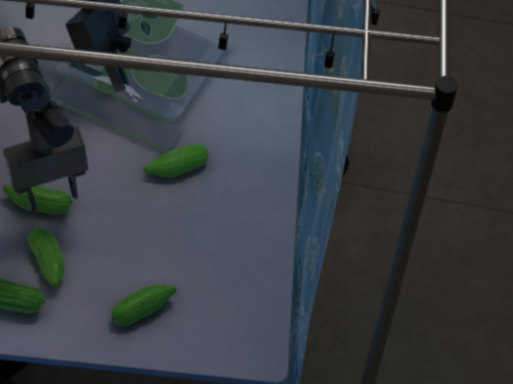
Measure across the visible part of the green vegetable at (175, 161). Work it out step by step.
Actual size ~ 12.6 cm
Edges: (149, 173), (207, 149)
Size in the image = sqrt((207 - 149)**2 + (173 - 149)**2) = 63 px
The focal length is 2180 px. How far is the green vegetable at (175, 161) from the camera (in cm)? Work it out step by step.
Distance = focal length * actual size / size in the image = 2180 * 12.6 / 63 = 436.0 cm
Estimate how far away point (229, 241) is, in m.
4.18
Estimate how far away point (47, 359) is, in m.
4.00
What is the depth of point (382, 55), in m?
5.47
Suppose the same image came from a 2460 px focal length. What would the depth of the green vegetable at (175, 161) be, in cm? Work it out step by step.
Distance = focal length * actual size / size in the image = 2460 * 12.6 / 63 = 492.0 cm
